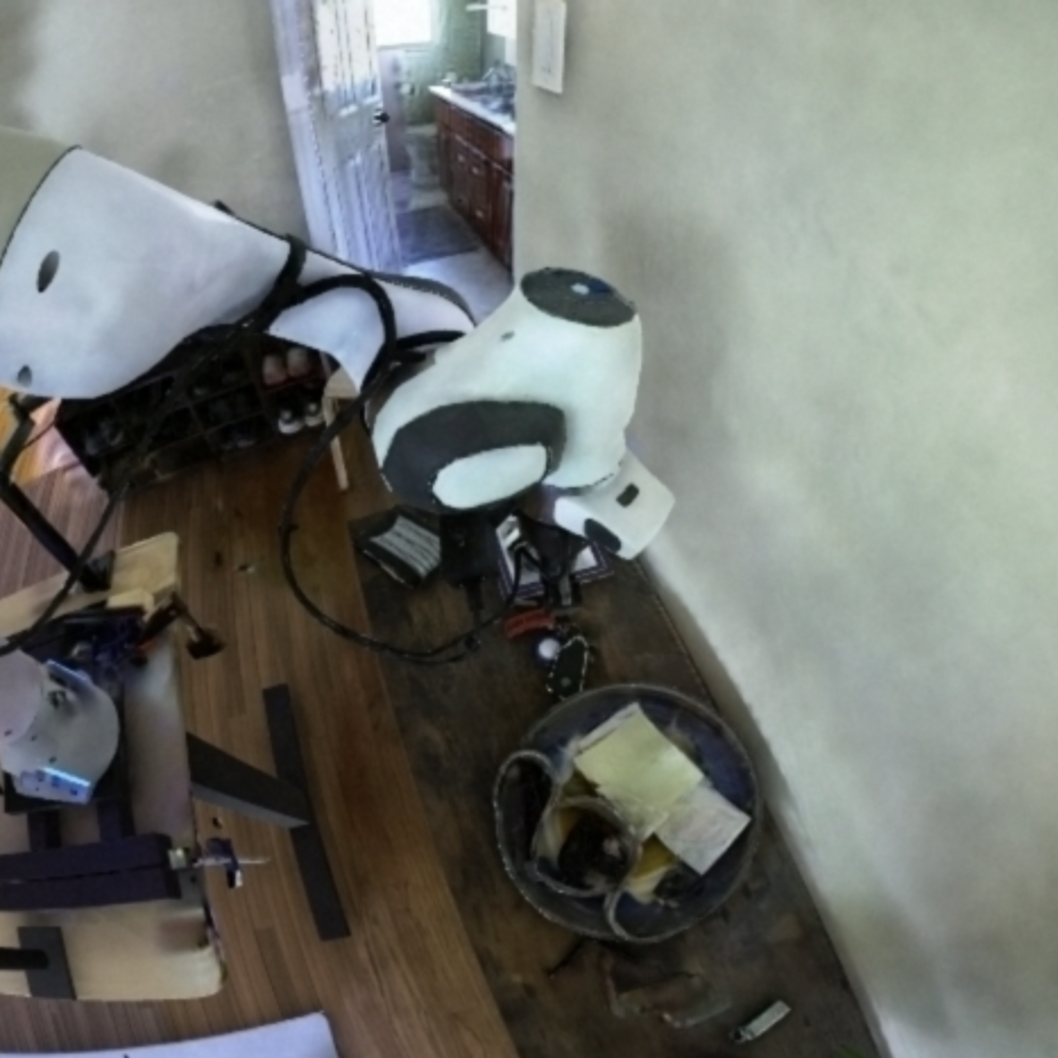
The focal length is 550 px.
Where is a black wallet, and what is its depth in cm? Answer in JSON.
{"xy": [413, 556], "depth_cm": 67.8}
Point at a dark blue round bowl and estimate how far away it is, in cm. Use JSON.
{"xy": [719, 744], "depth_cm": 54.8}
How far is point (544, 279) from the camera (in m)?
0.288
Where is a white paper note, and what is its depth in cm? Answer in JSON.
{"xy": [714, 816], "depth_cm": 50.4}
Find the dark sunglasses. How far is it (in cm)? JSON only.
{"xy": [576, 839], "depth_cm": 50.2}
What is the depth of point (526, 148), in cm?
63.8
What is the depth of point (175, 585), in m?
0.728
